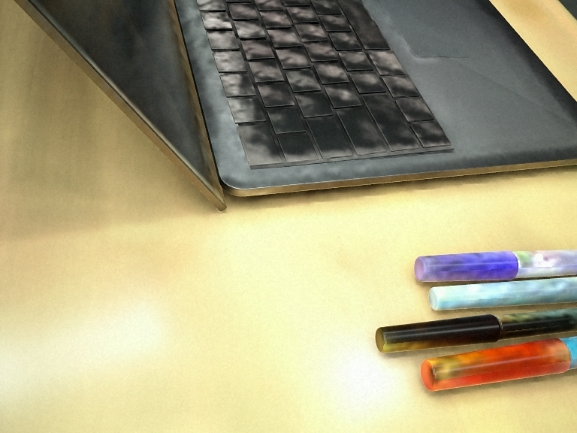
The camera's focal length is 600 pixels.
Need depth of the black pen @ (528,319) from the camera.
roughly 23.5 cm
Tell me the distance between the blue pen @ (560,289) and the black pen @ (528,319).
roughly 2.4 cm
Can you tell me whether the blue pen @ (560,289) or pixel (32,353) is closer to the camera?
pixel (32,353)
